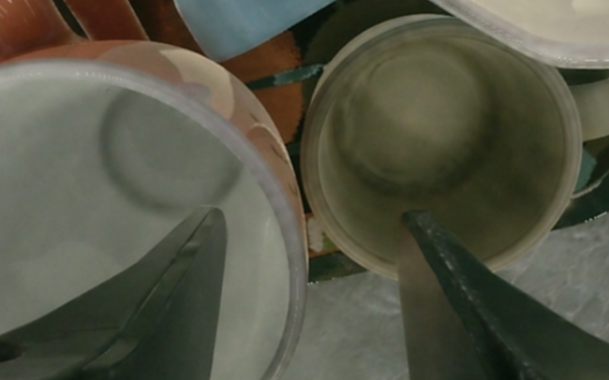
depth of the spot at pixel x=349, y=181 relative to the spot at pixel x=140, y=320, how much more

12.8 centimeters

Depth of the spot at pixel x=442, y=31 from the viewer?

16.6 centimeters

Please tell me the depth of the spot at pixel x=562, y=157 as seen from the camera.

17.6 centimeters

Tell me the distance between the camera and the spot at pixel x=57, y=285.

18.6 centimeters

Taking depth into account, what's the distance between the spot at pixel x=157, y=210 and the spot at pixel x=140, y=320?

14.4 centimeters

